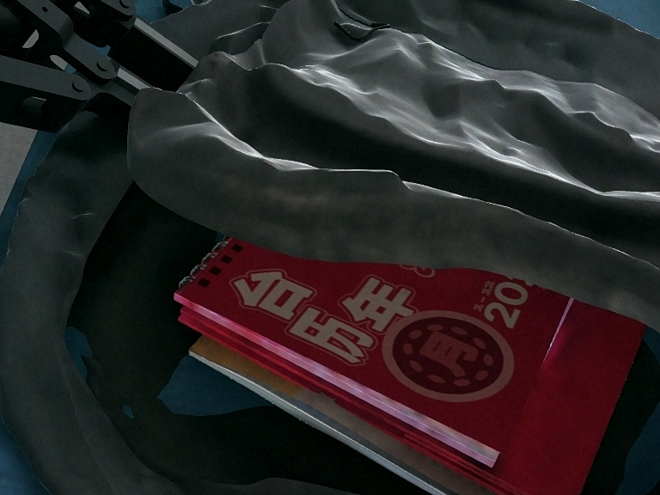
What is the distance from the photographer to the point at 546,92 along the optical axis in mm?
494

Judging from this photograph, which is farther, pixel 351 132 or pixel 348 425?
pixel 351 132

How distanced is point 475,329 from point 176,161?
0.148m

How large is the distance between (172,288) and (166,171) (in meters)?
0.111

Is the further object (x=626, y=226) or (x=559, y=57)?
(x=559, y=57)

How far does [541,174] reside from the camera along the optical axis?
1.214 feet

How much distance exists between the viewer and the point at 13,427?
32.5cm

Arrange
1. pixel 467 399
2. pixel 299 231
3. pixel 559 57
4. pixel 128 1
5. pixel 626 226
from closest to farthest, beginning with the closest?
pixel 299 231 → pixel 467 399 → pixel 626 226 → pixel 128 1 → pixel 559 57

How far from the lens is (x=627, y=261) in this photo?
0.757 ft

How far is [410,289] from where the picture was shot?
38.6 centimetres

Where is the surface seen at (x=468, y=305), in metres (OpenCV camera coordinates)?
(0.058, 0.024, 0.384)

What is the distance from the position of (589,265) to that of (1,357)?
214 millimetres

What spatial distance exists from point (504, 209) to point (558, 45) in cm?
35.3

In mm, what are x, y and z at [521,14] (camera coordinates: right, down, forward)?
(120, -146, 574)

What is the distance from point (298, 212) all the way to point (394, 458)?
13.0 cm

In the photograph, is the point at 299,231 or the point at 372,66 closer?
the point at 299,231

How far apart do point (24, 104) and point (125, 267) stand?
0.081 m

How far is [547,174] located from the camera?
37.4 centimetres

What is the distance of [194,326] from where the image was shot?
37.3 cm

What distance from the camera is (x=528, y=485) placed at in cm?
33.3

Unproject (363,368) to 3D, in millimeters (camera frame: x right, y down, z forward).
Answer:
(13, 46, 351)

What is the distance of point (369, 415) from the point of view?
35.5 cm

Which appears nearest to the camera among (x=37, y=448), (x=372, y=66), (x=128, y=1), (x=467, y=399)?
(x=37, y=448)
